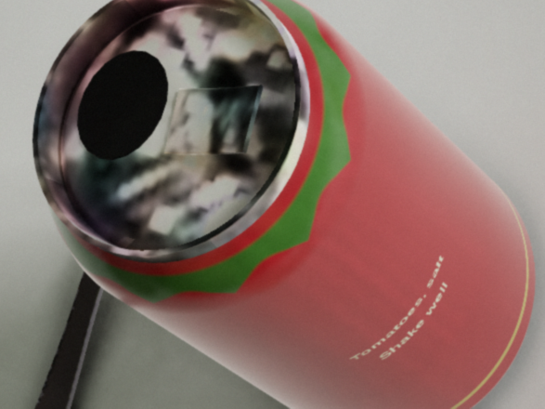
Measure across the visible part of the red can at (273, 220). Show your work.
True size ≈ 6.4 cm
Endpoints: (168, 330), (399, 90)
Apparent size = sqrt((399 - 168)^2 + (330 - 90)^2) = 333 px
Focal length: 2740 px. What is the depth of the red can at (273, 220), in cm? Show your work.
Depth = focal length * true size / apparent size = 2740 * 6.4 / 333 = 52.7 cm
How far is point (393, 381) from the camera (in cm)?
55.2
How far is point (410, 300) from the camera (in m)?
0.533
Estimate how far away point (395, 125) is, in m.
0.517
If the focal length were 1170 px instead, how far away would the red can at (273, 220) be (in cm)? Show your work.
Depth = focal length * true size / apparent size = 1170 * 6.4 / 333 = 22.5 cm
